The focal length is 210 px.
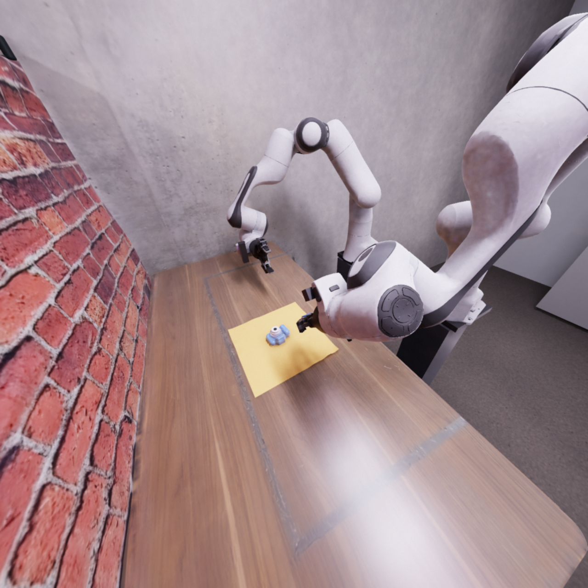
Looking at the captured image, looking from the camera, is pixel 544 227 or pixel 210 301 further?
pixel 210 301

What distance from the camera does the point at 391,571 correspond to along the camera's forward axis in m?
0.350

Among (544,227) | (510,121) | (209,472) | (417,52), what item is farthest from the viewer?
(417,52)

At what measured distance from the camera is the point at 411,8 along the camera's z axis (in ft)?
3.626

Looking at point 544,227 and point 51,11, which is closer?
point 544,227

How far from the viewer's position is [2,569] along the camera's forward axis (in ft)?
0.783

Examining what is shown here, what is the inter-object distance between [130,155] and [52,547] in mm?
1215

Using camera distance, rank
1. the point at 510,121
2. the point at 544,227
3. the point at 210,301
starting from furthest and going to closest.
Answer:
the point at 210,301
the point at 544,227
the point at 510,121

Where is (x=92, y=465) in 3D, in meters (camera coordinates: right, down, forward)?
(-0.372, 0.316, 0.385)

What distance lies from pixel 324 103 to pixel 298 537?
66.54 inches

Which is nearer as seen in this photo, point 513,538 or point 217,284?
point 513,538

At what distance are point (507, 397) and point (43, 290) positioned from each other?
2.208m

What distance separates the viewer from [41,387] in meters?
0.350

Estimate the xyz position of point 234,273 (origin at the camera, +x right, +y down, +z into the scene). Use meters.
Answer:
(-0.326, -0.114, 1.139)

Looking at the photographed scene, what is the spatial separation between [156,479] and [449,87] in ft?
8.174

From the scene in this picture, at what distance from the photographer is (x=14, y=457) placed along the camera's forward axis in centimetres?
28.2

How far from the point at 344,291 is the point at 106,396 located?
58.7 cm

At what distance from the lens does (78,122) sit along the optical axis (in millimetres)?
813

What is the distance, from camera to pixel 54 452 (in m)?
0.334

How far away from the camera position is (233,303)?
93.6 cm

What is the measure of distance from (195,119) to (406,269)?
3.846 ft

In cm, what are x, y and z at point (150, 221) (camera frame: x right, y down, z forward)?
(-73.6, -37.5, 107.6)

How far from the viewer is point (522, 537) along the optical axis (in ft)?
1.207
